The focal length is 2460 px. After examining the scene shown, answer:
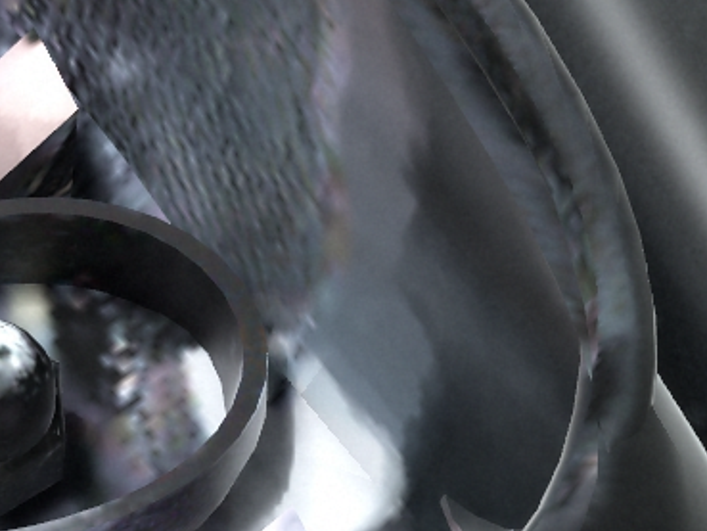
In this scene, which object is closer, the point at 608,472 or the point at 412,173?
the point at 608,472

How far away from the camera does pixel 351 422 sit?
0.29m

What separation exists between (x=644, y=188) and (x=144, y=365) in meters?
0.07

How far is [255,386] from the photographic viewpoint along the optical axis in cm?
28.4

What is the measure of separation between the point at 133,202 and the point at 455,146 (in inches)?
3.01

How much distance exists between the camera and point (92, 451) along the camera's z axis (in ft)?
0.97

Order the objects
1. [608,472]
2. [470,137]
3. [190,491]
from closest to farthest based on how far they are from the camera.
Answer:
1. [608,472]
2. [470,137]
3. [190,491]

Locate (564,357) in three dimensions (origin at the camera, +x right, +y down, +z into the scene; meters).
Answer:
(0.022, 0.009, 0.252)

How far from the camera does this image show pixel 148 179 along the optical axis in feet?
1.01

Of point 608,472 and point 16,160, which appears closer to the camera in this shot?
point 608,472

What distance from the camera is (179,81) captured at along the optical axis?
29.5 centimetres

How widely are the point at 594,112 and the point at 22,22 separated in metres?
0.07

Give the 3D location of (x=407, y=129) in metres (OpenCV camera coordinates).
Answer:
(0.006, -0.014, 0.254)

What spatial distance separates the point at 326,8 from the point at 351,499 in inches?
2.57

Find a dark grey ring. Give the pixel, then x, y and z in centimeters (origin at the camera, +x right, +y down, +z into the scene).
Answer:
(117,265), at (-2.9, 0.0, 30.0)

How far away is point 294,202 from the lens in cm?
28.4

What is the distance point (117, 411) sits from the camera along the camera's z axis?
0.30m

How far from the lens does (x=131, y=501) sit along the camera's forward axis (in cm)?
27.4
